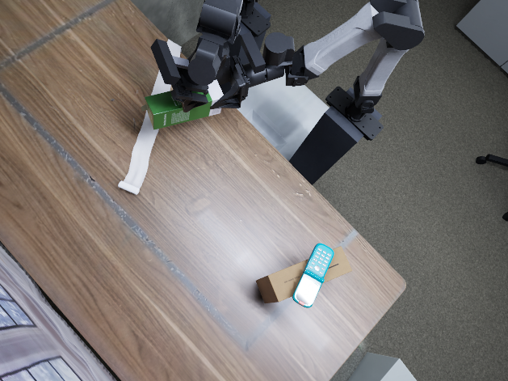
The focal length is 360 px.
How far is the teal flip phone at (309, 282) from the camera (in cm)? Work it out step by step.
Physical size ≈ 15.5 cm
Edges: (300, 304), (327, 246)
Size in pixels = √((327 − 300)² + (304 − 246)²) = 64 px
Depth = focal length × physical size ÷ size in pixels = 360 × 15.5 ÷ 64 = 87.2 cm
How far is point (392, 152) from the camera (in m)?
2.17
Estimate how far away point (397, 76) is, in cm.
231.5
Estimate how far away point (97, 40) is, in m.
1.09
